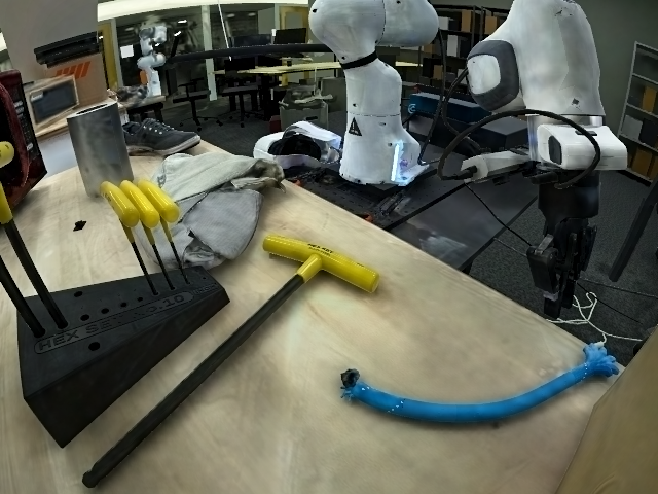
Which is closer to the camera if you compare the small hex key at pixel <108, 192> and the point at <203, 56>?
The small hex key at pixel <108, 192>.

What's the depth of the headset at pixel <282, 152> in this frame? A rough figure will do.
33 in.

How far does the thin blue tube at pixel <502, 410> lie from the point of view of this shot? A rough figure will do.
7 in.

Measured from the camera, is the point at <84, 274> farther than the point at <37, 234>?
Nope.

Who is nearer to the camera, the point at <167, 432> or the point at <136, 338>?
The point at <167, 432>.

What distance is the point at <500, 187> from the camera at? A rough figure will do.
31 in.

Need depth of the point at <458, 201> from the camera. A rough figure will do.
29 in.

